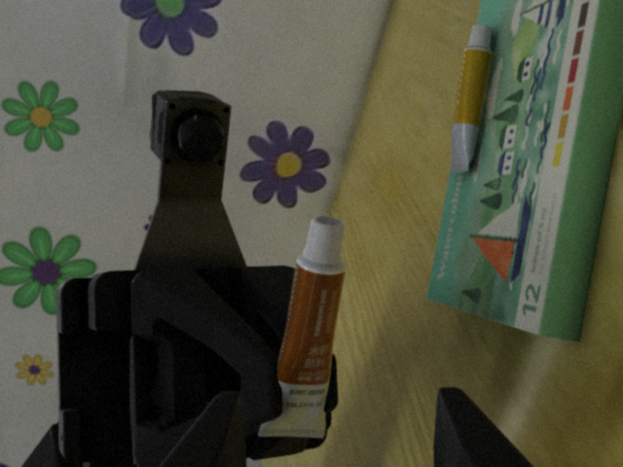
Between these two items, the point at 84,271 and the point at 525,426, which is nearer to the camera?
the point at 525,426

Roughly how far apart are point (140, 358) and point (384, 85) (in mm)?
328

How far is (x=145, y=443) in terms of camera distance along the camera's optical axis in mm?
243

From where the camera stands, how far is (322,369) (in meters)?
0.195

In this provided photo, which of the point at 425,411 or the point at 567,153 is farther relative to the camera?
the point at 425,411

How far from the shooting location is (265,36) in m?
0.536

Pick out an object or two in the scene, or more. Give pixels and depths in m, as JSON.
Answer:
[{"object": "yellow ochre paint tube", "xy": [461, 137], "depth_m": 0.324}, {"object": "reddish brown paint tube", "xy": [306, 310], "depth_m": 0.186}]

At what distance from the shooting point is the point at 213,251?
29.7 centimetres

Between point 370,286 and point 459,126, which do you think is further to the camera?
point 370,286

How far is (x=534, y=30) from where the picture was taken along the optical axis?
296 millimetres

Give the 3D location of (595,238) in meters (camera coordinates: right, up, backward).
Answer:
(0.098, -0.002, -0.260)

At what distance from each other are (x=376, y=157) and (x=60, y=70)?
22.7 centimetres

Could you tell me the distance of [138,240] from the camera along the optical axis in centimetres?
58.8

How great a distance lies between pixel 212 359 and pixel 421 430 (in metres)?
0.134

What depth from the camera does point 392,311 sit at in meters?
0.435

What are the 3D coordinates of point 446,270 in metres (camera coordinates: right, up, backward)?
(0.060, -0.017, -0.335)

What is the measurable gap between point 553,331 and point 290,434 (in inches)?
4.13

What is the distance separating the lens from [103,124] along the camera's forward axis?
1.778ft
